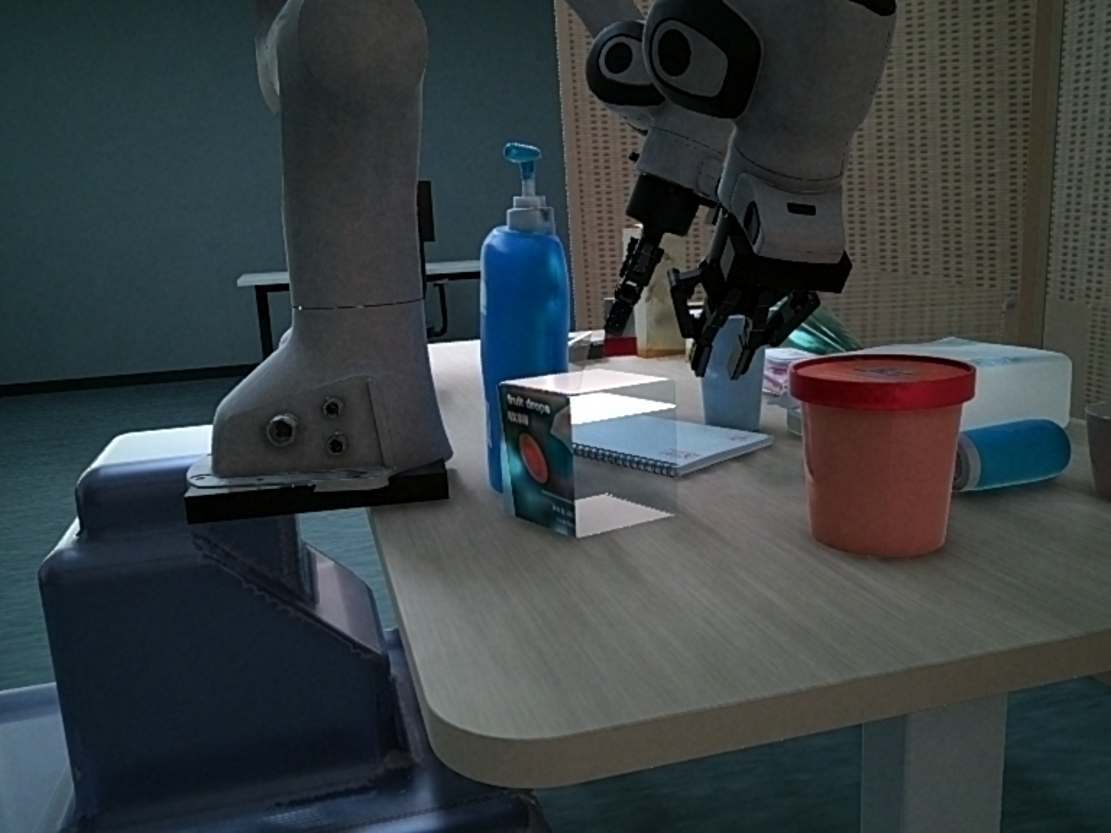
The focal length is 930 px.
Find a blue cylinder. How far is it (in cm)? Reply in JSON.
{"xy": [1036, 449], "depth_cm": 70.6}
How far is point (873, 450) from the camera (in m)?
0.574
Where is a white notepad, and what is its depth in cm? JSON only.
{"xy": [725, 446], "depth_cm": 85.1}
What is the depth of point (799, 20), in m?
0.616
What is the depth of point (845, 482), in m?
0.589
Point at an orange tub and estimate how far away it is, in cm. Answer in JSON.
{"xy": [874, 493], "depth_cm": 58.1}
